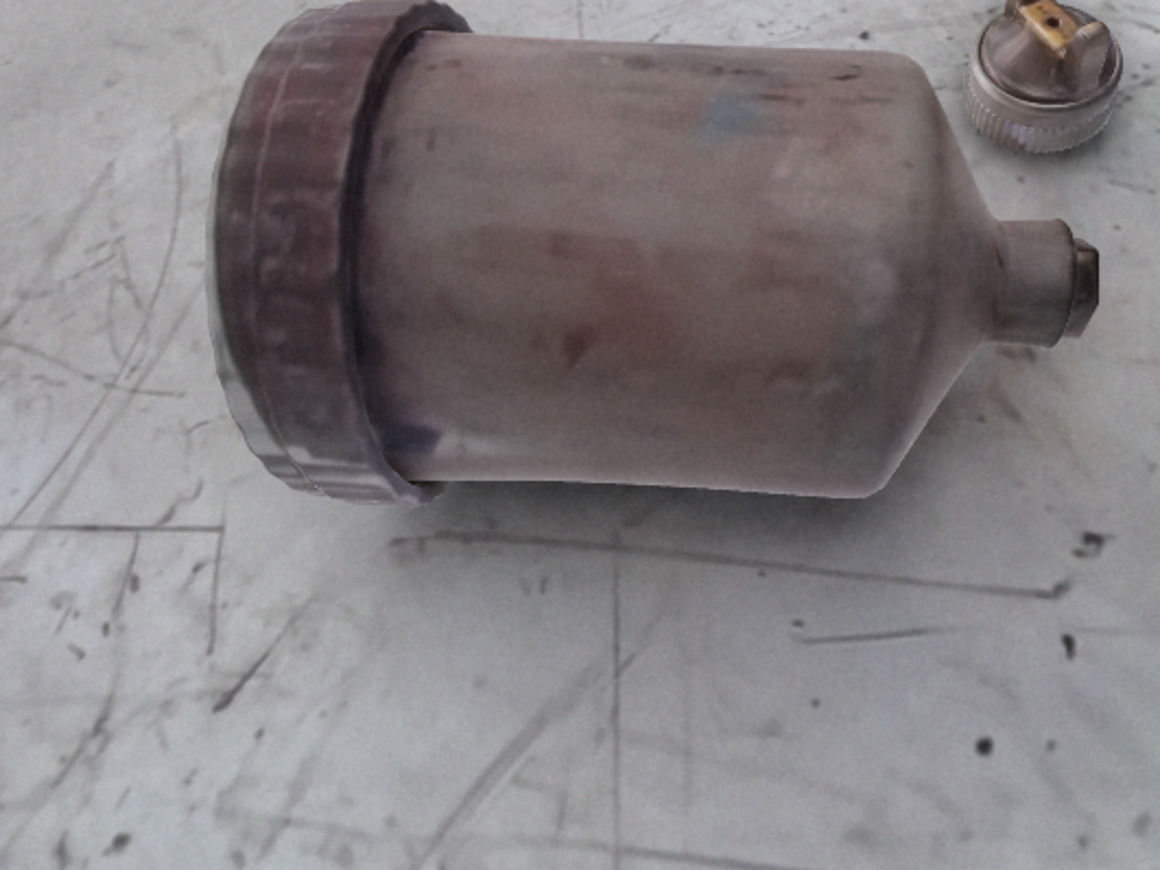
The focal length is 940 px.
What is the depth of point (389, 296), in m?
0.145
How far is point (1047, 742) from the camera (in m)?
0.174
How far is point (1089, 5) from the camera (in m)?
0.257
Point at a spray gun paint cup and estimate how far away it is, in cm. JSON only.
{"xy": [695, 184], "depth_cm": 14.2}
